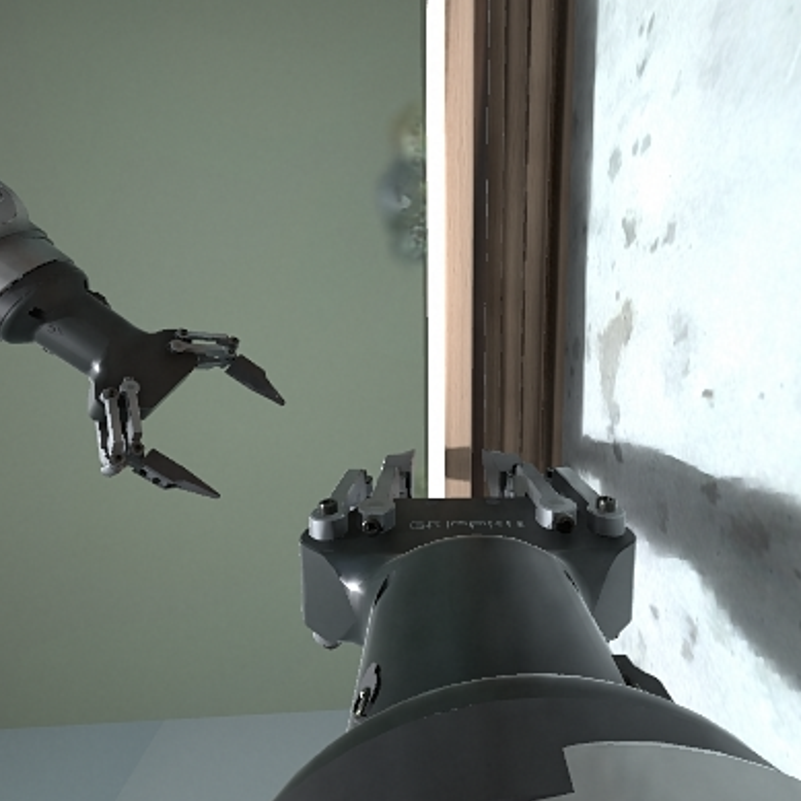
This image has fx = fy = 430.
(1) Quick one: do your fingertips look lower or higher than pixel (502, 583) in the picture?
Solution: higher
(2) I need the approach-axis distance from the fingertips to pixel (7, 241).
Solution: 6.1 centimeters
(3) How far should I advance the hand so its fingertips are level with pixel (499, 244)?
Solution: 5.8 centimeters
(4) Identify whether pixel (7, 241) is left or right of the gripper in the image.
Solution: left
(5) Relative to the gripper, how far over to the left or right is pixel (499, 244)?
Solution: 3.6 centimeters to the right
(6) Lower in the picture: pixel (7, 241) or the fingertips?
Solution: the fingertips
